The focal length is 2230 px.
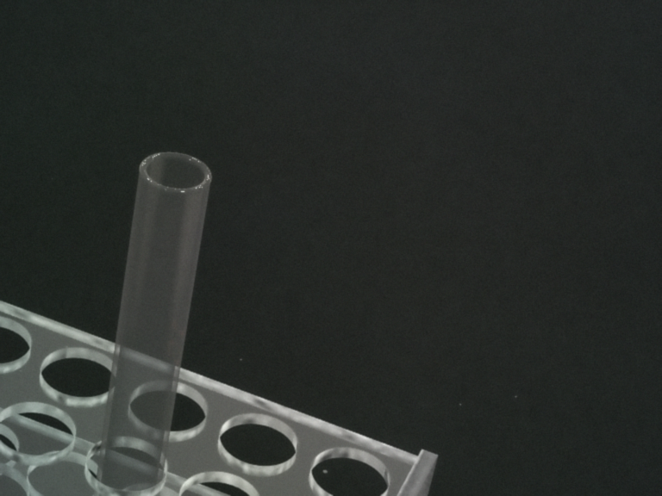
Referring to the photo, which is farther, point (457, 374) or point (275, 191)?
point (275, 191)

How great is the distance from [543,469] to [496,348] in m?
0.057

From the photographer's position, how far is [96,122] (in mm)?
776

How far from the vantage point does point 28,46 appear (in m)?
0.809

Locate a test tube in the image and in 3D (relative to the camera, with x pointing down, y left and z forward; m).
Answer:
[179,204], at (-0.009, 0.032, 0.480)

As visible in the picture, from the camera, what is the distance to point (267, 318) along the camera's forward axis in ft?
2.304

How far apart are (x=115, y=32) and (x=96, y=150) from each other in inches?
3.15

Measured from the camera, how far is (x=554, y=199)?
786mm

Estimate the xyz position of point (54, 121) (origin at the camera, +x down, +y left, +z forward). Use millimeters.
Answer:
(-44, 95, 772)

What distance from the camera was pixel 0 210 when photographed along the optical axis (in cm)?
72.4

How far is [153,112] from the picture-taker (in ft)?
2.583

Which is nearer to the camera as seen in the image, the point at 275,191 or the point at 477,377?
the point at 477,377

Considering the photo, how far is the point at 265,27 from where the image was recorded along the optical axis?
84.9 centimetres

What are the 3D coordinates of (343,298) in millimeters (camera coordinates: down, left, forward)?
(16, -4, 717)

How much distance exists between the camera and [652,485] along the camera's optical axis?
2.192ft

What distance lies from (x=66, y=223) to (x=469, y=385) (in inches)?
5.59

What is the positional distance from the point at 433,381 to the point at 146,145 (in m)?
0.146

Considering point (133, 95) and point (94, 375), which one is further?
point (133, 95)
